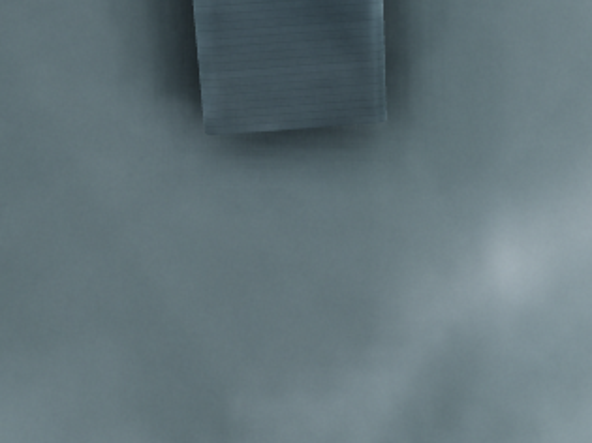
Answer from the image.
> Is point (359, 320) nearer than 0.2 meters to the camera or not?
yes
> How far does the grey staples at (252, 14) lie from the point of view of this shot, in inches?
3.2 inches
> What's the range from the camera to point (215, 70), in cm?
8.4 centimeters
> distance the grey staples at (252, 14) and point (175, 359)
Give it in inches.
1.2 inches
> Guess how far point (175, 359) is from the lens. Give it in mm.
99 millimeters
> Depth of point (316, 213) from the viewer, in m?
0.095 meters
